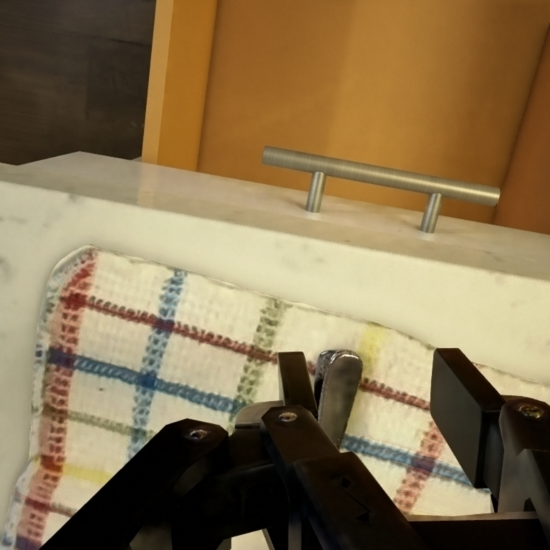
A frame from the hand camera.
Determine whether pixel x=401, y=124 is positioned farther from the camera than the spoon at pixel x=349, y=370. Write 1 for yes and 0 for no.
1
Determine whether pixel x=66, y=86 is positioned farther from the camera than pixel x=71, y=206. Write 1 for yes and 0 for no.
1
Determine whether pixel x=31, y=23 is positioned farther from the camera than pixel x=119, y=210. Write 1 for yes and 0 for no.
1
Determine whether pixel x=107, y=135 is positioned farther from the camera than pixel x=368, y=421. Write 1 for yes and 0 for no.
1
